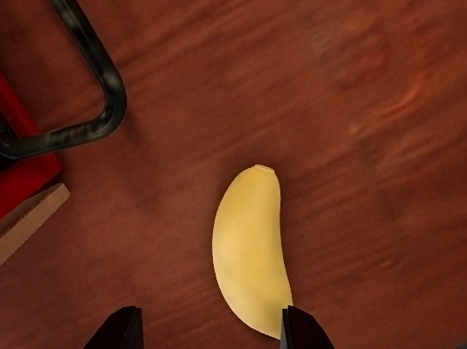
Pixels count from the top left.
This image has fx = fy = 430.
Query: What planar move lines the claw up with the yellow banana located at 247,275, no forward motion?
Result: 0.016m to the right, 0.006m up
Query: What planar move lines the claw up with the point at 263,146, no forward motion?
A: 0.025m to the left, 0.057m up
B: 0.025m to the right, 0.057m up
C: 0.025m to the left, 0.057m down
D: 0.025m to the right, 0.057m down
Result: B
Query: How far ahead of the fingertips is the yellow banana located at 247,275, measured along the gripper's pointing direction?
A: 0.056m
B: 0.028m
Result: B
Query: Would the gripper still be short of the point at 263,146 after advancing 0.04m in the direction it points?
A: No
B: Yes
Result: B
